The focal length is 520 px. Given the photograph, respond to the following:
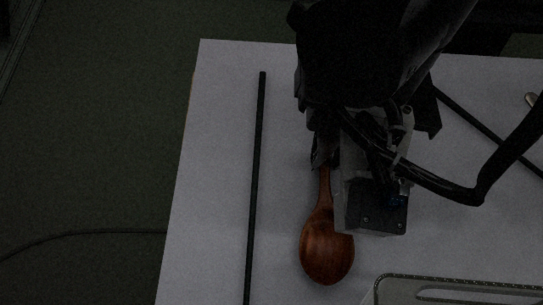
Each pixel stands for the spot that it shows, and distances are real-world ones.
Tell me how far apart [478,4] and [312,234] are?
1.041 ft

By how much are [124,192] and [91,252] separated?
5.62 inches

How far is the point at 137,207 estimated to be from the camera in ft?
3.639

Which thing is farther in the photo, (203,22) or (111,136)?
(203,22)

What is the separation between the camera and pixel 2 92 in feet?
4.028

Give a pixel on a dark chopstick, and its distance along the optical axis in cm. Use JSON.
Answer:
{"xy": [254, 171], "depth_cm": 43.9}

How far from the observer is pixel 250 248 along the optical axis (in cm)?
40.5

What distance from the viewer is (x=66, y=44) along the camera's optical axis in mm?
1335

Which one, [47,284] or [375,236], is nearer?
[375,236]

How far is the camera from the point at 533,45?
1409 millimetres

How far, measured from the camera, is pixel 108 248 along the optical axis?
3.477 feet

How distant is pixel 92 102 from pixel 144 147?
18.5cm

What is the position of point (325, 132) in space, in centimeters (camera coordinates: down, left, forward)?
(-1.4, -3.7, 36.2)

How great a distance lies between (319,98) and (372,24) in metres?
0.117

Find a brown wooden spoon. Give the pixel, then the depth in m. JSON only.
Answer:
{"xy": [333, 262], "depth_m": 0.402}

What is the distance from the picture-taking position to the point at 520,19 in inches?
21.52

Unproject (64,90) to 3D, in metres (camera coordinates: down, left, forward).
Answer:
(-0.150, 0.501, 1.260)

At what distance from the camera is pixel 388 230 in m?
0.303

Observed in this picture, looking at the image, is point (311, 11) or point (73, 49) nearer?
point (311, 11)
